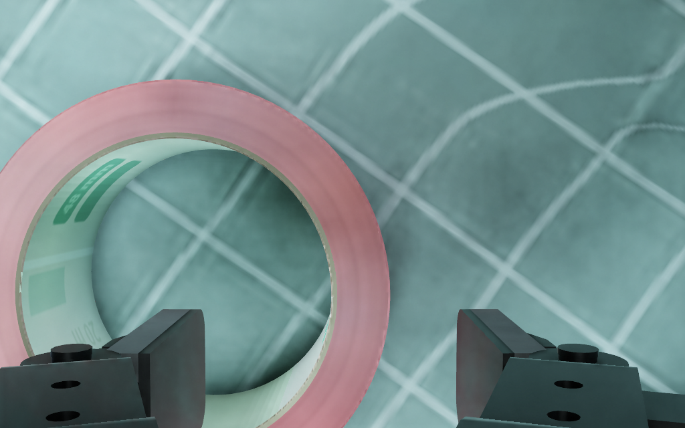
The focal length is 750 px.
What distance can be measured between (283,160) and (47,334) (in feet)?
0.246

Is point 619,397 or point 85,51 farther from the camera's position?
point 85,51

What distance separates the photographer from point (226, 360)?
224 millimetres

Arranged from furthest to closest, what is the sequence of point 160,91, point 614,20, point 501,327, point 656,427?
point 614,20
point 160,91
point 501,327
point 656,427

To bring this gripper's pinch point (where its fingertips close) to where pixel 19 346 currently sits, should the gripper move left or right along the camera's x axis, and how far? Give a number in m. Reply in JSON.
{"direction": "left", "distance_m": 0.074}

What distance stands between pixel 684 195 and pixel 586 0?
0.210ft

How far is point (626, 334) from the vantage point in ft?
0.725

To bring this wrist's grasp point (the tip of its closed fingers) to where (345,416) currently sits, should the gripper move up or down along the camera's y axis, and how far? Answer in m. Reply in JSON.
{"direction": "down", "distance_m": 0.020}

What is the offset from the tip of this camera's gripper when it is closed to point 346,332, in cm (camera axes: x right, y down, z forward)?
(0.3, 0.0, 4.1)

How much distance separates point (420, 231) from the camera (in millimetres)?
221

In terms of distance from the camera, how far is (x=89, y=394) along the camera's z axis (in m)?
0.063

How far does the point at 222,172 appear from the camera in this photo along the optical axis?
0.728 ft

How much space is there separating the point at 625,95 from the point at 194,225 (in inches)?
5.21

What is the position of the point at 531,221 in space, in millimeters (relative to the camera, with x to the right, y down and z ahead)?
(56, 2, 221)

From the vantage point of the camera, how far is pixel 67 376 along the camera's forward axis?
0.223 feet

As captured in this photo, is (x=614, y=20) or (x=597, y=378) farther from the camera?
(x=614, y=20)

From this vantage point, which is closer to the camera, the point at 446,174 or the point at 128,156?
the point at 128,156

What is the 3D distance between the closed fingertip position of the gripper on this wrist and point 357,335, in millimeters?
41

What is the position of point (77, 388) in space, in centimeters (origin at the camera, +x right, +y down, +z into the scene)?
(-2.3, 1.5, 6.5)

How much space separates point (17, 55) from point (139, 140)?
7.4 centimetres

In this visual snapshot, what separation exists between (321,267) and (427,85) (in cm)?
6.2

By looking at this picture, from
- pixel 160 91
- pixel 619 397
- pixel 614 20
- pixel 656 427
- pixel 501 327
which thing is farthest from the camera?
pixel 614 20

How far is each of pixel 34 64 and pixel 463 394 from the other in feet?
0.536

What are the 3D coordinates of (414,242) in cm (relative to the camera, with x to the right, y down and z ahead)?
(2.1, 0.8, 22.1)

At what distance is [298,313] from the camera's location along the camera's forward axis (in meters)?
0.223

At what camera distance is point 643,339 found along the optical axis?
0.221 meters

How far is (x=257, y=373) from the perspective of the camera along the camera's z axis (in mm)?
224
